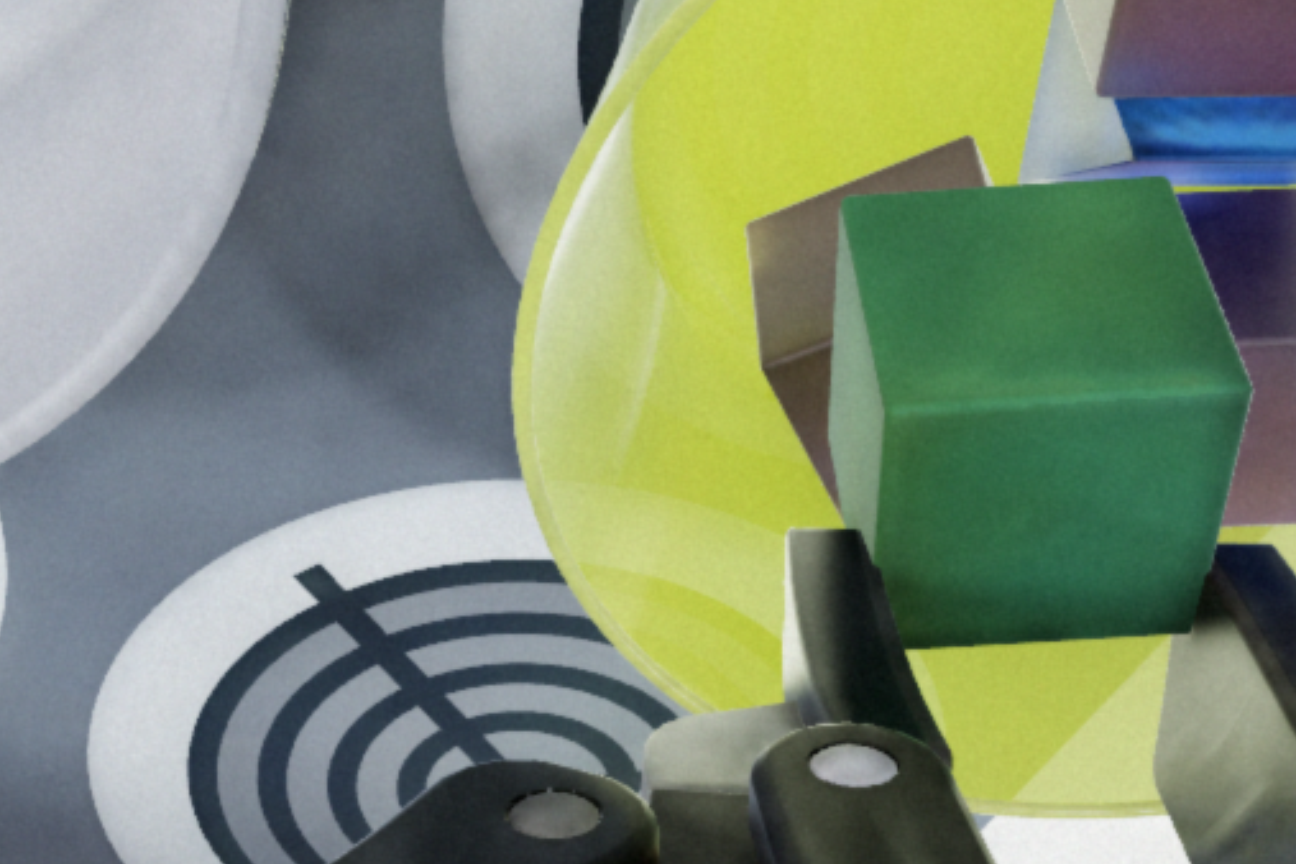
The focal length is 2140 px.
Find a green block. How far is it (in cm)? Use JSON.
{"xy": [1036, 415], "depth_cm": 14.7}
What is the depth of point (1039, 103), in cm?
21.3
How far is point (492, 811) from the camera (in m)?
0.119
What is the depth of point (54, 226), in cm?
18.1
